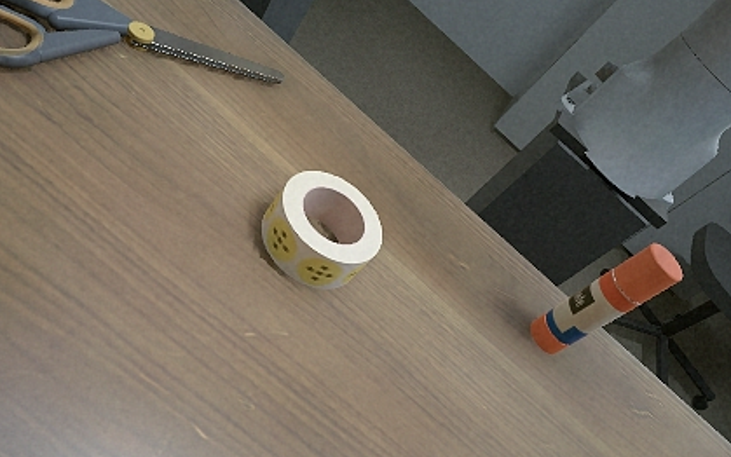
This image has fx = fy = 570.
Which lies at a shorter distance from the camera: pixel (302, 272) or the orange glue stick at pixel (574, 325)? Tell me briefly. Pixel (302, 272) sits closer.
Is pixel (365, 161) more remote from the camera than the white tape roll at pixel (342, 201)? yes
Is pixel (377, 238) nearer than 19 in to the camera or not? yes
